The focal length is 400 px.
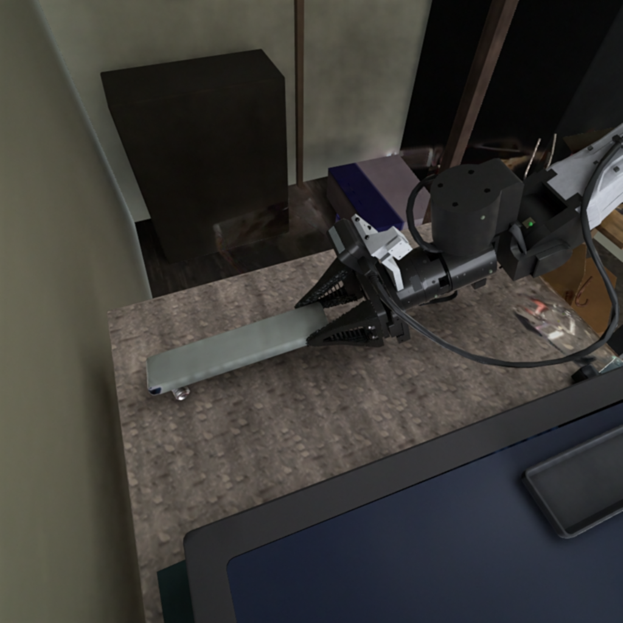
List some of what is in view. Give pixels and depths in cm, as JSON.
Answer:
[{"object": "long pale gray tray", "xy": [249, 351], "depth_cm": 41.6}, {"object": "long dark gray tray", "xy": [584, 481], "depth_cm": 30.3}]

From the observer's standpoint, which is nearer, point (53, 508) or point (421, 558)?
point (421, 558)

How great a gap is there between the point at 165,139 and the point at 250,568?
1410 mm

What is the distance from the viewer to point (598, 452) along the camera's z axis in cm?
31.6

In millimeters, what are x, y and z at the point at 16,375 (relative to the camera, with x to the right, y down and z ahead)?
(-282, 61, 382)

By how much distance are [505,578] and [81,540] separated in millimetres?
391

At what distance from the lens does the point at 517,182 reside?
12.87 inches

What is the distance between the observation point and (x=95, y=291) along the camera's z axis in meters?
0.78

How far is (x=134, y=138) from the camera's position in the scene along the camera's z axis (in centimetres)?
132.4

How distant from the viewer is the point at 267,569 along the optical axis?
267 mm

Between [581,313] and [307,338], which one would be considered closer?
[307,338]

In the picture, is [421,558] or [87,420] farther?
[87,420]

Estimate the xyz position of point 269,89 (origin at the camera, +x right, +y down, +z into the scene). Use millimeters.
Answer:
(-145, -763, 1375)

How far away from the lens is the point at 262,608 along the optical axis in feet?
0.84

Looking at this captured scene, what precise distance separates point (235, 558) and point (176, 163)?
4.709 feet

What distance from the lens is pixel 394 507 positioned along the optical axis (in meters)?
0.29

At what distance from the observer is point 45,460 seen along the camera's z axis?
0.38 metres

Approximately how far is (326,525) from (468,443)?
12.9 cm
